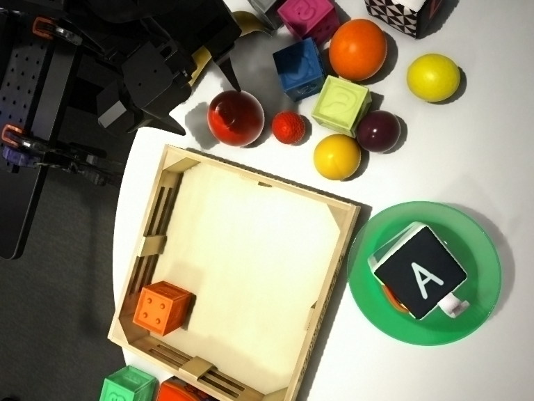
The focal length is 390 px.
The estimated width of the red strawberry is 4.5 cm.
The real width of the dark purple plum is roughly 5.2 cm.
Comparing the shallow wooden box seen at (247,291) with the yellow-green cube seen at (338,97), the object at greater depth is the shallow wooden box.
The distance from the camera to the dark purple plum is 47.4 cm.
